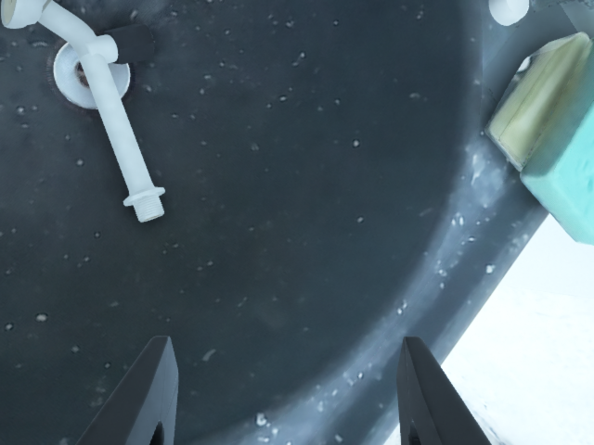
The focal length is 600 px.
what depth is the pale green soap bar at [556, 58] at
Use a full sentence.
The pale green soap bar at [556, 58] sits 0.366 m from the camera.
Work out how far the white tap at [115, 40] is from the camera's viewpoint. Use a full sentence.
The camera sees the white tap at [115, 40] at a depth of 0.464 m.
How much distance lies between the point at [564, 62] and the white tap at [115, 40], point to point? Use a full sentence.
Measured in 3D, the distance from the point at [564, 62] to the white tap at [115, 40] is 0.324 m.
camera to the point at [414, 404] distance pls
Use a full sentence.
From the lens, the point at [414, 404] is about 0.103 m away.
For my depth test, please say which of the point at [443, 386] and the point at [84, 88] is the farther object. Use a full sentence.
Between the point at [443, 386] and the point at [84, 88], the one lying at greater depth is the point at [84, 88].
